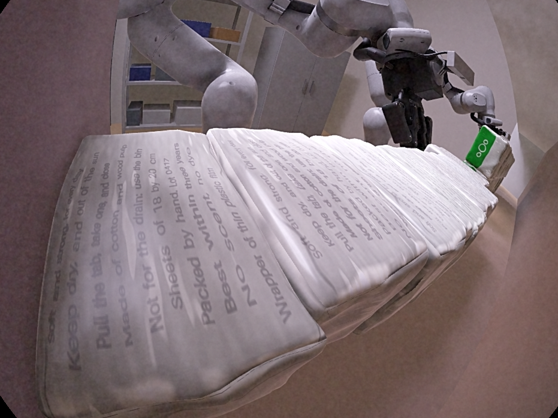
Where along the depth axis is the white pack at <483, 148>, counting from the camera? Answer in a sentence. Measured from the camera, the white pack at <483, 148> is 11.2 inches away.
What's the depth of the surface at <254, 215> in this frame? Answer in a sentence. From where the picture was taken, the surface at <254, 215> is about 2.6 inches away.
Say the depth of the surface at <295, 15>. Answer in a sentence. Relative to the camera, the surface at <295, 15> sits at a depth of 13.1 inches.
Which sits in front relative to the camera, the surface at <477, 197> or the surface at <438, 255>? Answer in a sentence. Of the surface at <477, 197> and the surface at <438, 255>, the lower depth value goes to the surface at <438, 255>.
